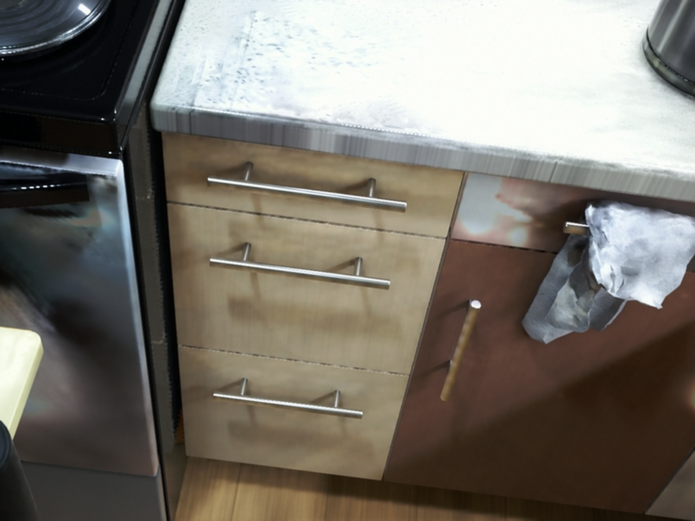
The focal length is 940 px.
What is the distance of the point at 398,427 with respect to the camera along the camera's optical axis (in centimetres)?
134.9

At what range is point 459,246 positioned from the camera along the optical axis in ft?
3.41

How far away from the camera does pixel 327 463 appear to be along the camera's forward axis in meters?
1.45

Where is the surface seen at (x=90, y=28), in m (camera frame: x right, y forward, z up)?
(-0.237, 0.868, 0.214)

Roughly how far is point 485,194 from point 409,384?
0.39 metres

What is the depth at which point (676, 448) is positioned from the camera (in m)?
1.32

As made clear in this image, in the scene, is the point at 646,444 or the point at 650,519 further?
the point at 650,519

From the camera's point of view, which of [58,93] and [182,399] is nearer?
[58,93]

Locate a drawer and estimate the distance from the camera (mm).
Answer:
(344, 411), 1266 mm

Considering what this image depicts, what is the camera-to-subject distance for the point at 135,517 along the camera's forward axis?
54.64 inches

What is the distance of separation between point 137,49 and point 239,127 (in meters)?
0.12

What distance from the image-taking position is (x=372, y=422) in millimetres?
1345

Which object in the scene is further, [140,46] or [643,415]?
[643,415]

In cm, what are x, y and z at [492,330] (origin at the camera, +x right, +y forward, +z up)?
(17.8, 115.4, -8.6)

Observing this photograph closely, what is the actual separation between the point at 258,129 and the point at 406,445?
0.66m

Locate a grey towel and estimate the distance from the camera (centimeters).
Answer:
[577, 280], 98.8 centimeters

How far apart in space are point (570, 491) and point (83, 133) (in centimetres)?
98.2

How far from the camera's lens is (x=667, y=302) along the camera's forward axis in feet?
3.55

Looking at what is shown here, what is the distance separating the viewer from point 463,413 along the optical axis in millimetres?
1304
